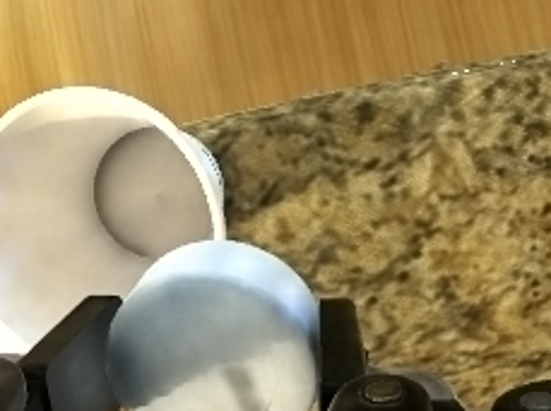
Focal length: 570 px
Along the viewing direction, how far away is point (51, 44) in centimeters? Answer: 111 centimeters
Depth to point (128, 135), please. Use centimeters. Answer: 26 centimeters
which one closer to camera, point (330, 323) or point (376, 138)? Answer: point (330, 323)
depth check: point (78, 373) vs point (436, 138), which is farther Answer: point (436, 138)
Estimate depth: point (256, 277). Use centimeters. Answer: 10 centimeters
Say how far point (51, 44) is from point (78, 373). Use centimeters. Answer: 117 centimeters
